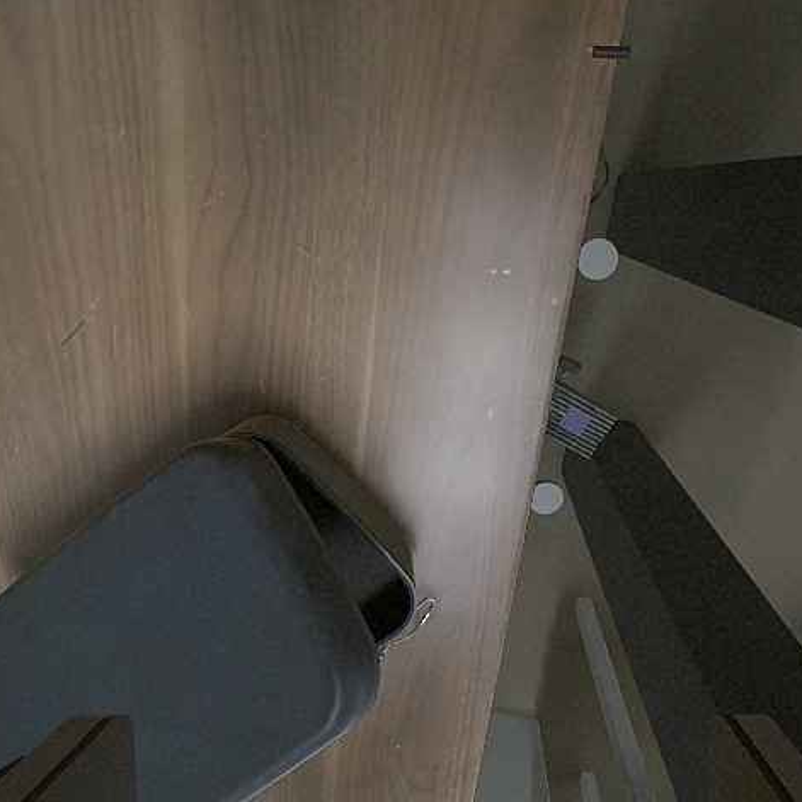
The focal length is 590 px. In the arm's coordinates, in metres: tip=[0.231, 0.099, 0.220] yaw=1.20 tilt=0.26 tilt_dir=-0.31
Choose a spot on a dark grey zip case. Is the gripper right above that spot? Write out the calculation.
Dark grey zip case: pixel (181, 578)
Where the gripper would land: (451, 341)
Gap right in the image ≈ -0.125 m
Gap up in the image ≈ -0.088 m
Image right, in the arm's axes = (cos(yaw), sin(yaw)) = (cos(1.20), sin(1.20)) = (0.362, 0.932)
Image up, in the arm's axes = (-sin(yaw), cos(yaw)) = (-0.932, 0.362)
Move = gap right × image right + gap up × image up = -0.125 × (0.362, 0.932) + (-0.088) × (-0.932, 0.362) = (0.037, -0.148) m
Target = tip + move = (0.231, 0.099) + (0.037, -0.148) = (0.268, -0.049) m
Distance to move = √(0.037² + (-0.148)²) = 0.153 m
Lined up (within 0.02 m)? 0.153 ≥ 0.02, so no
